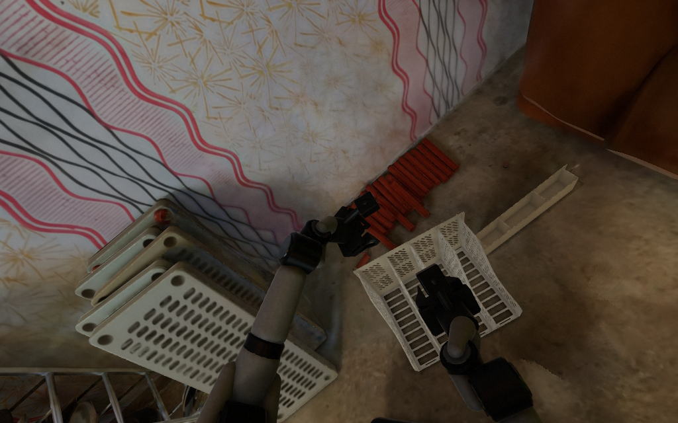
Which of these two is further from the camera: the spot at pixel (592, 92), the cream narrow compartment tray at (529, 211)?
cream narrow compartment tray at (529, 211)

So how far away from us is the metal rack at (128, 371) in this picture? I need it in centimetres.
92

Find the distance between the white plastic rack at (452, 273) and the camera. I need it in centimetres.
96

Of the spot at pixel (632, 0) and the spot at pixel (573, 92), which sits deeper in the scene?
spot at pixel (573, 92)

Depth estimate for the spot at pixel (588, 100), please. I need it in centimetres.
85

